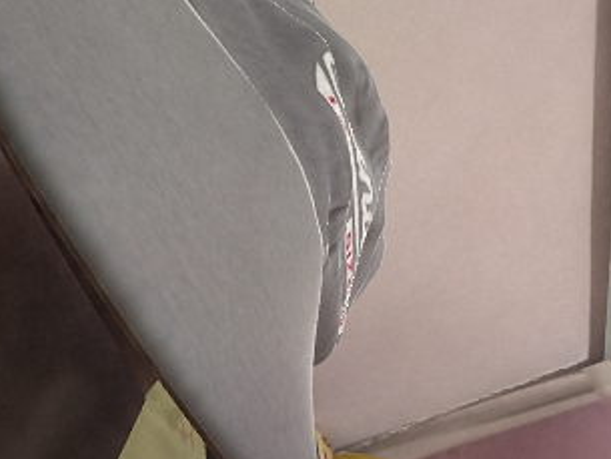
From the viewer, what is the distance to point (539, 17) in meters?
0.504

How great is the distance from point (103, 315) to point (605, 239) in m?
0.732

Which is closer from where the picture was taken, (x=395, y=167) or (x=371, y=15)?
(x=371, y=15)

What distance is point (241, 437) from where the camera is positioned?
1.82 inches

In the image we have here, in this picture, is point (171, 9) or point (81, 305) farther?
point (81, 305)

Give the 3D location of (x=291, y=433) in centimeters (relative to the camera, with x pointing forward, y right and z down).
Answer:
(6.1, -0.2, 2.4)

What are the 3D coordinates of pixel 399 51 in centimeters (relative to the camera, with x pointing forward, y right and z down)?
(50.2, 8.5, -16.0)

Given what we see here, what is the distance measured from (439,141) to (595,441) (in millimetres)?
626

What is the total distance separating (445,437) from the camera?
3.006ft

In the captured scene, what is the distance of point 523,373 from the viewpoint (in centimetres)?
90.5

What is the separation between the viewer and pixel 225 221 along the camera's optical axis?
0.234 ft

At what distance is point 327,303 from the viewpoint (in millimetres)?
144

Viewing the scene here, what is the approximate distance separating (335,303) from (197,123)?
0.081m

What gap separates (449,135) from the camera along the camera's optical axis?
56.9cm

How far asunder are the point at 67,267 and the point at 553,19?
514 mm

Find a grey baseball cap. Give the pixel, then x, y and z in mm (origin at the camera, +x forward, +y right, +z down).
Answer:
[239,145], at (94, -11, -14)

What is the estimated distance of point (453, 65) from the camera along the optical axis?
1.706ft

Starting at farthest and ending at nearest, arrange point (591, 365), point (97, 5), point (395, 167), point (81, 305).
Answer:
1. point (591, 365)
2. point (395, 167)
3. point (81, 305)
4. point (97, 5)
